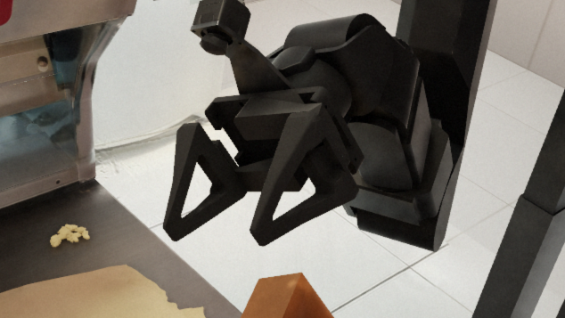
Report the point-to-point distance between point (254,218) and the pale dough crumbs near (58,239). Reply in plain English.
My estimate is 40.2 cm.
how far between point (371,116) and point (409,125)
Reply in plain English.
roughly 5.7 cm
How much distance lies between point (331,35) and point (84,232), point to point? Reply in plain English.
About 38.2 cm, straight-line.
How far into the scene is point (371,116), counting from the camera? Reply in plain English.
61.1 cm.
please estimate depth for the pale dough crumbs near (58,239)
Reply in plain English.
The camera is 81.1 cm from the pale dough crumbs near (58,239).
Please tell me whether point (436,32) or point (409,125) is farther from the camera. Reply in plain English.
It's point (436,32).
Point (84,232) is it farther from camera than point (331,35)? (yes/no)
yes
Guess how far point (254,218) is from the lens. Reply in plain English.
Its depth is about 47.1 cm.
